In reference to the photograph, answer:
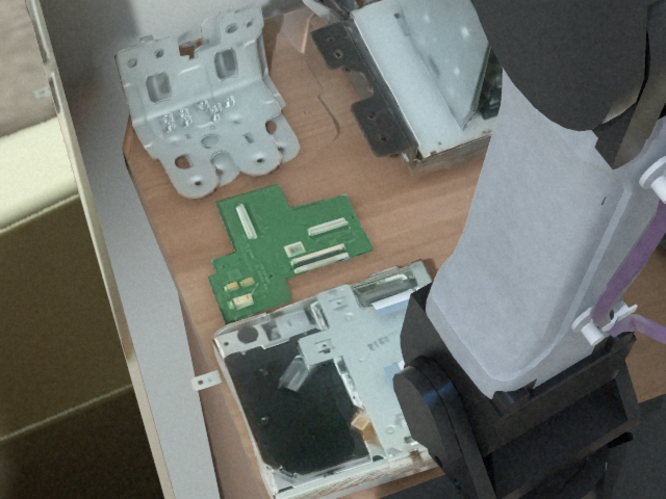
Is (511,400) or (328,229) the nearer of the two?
(511,400)

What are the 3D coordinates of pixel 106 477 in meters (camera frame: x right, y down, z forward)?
(-0.171, 0.173, 1.277)

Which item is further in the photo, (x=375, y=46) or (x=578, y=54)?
(x=375, y=46)

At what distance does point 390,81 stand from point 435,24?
60mm

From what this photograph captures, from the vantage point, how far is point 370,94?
1.21m

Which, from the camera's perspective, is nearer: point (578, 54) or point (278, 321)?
point (578, 54)

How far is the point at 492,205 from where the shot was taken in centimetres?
57.4

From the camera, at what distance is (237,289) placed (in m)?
1.11

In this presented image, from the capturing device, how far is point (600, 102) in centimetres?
43.6

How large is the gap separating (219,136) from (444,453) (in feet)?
1.85

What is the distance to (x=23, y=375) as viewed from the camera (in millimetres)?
1173

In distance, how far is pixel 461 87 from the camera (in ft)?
3.69

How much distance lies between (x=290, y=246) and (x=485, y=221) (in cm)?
55.4

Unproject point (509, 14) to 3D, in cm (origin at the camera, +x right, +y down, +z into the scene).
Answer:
(4.8, -6.4, 45.6)

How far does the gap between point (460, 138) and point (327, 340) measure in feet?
0.62

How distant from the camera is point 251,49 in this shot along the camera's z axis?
1213mm

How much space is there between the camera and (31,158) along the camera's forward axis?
1.05 meters
